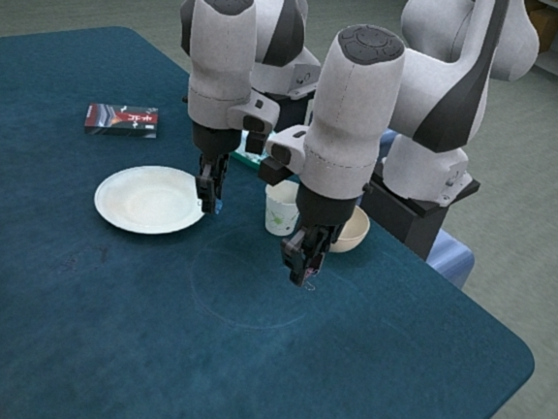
the depth at the spot at [141, 116]? 117.9 centimeters
depth from camera for the white plate @ [135, 199] 97.9 centimeters
Does the camera see the spot at [266, 285] at a greater distance than the spot at [311, 399]? yes
Farther one, the spot at [90, 282] or the spot at [145, 205]? the spot at [145, 205]
How far does the spot at [311, 399] sit from the white plate @ [135, 199]? 49.0 centimeters
Is the spot at [287, 336] less than 60 centimeters out from the lens? no
From the camera, how far is the spot at [91, 320]? 76.8 centimeters
